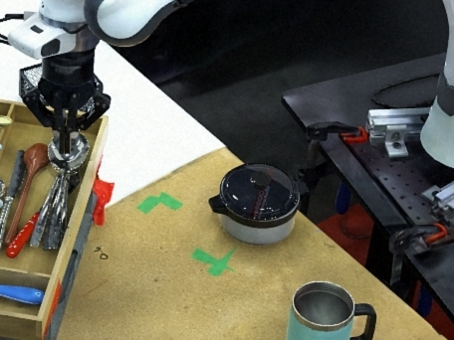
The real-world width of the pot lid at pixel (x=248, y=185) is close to 0.4 ft.
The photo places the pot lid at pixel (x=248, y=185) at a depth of 8.0 ft.
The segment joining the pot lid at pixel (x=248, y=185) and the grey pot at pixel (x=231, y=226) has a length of 0.2 ft.
